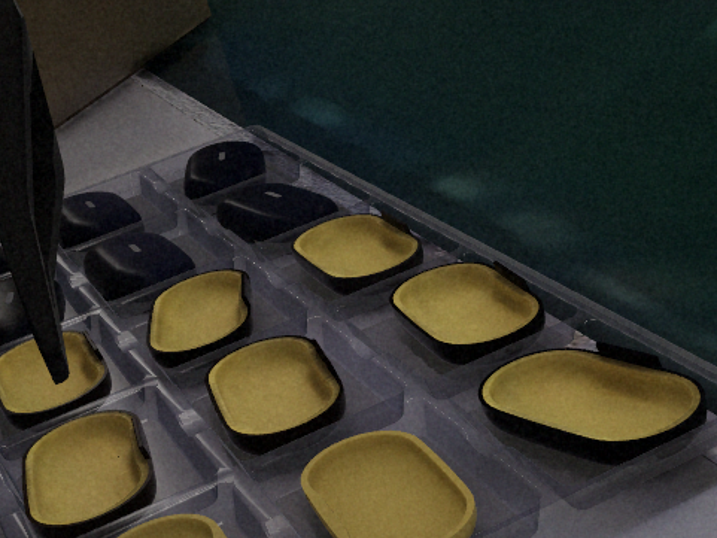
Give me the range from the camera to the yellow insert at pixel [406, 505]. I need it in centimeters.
47.6 cm

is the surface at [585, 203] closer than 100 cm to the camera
yes

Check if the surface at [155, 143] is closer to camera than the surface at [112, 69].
yes

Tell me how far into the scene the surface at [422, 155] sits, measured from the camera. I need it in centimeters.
81.8 cm

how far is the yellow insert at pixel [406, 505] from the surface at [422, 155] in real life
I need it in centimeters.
36.9 cm

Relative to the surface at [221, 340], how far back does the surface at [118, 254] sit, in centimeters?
12.5 cm

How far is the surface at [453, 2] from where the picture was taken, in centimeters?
114.2 cm

